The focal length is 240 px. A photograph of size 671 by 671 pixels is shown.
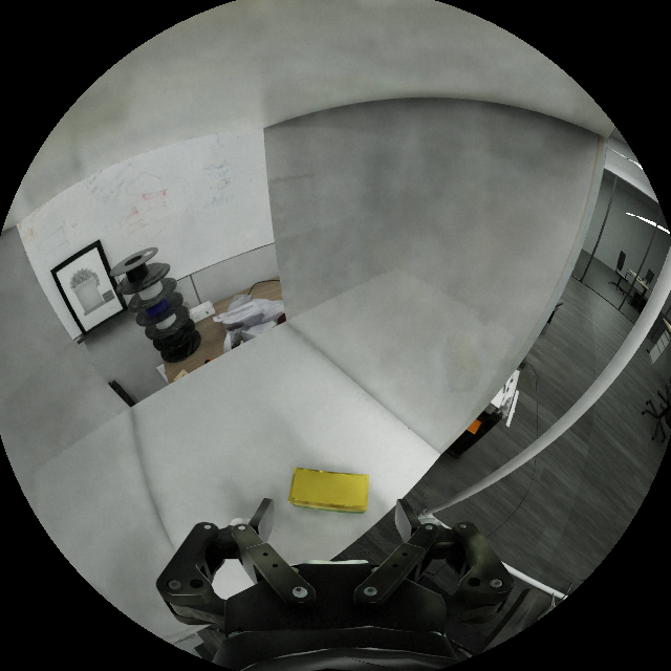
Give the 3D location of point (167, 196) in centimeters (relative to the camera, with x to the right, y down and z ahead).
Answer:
(-65.7, -54.3, 66.9)

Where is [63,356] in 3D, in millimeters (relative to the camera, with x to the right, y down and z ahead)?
(-269, 21, 126)

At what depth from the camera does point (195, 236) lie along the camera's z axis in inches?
33.45

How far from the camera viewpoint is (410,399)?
22.3 cm

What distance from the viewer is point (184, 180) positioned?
0.678 meters

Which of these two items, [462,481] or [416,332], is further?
[462,481]

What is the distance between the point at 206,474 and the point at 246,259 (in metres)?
1.069

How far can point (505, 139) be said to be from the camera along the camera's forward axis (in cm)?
6.6

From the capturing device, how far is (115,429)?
0.178 metres

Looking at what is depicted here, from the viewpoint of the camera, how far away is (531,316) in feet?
0.330

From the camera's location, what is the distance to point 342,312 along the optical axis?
24.7 cm

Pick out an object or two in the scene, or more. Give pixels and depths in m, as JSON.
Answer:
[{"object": "crumpled white sheet", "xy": [254, 310], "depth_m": 0.883}, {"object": "filament spool", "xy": [158, 331], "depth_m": 0.725}, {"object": "yellow block", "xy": [336, 489], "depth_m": 0.165}]

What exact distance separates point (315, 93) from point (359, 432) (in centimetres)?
29.2

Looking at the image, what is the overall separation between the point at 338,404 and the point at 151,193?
1002mm

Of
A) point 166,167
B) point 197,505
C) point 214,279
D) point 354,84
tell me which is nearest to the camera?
point 354,84

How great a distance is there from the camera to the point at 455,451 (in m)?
1.196

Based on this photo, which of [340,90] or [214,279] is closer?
[340,90]

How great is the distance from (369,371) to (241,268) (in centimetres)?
104.2
